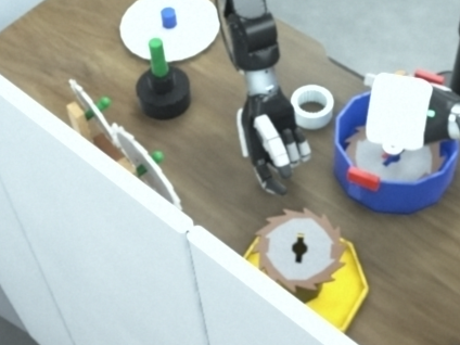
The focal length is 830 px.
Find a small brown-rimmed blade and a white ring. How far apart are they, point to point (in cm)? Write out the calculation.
Small brown-rimmed blade: pixel (321, 246), depth: about 114.0 cm
White ring: pixel (318, 120), depth: about 136.6 cm
Offset across the image: about 16.5 cm
Depth offset = 136.6 - 114.0 = 22.6 cm
Total distance = sqrt(offset across the image^2 + depth offset^2) = sqrt(16.5^2 + 22.6^2) = 28.0 cm
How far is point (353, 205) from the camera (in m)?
1.277
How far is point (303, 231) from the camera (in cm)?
115.8
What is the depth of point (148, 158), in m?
1.138
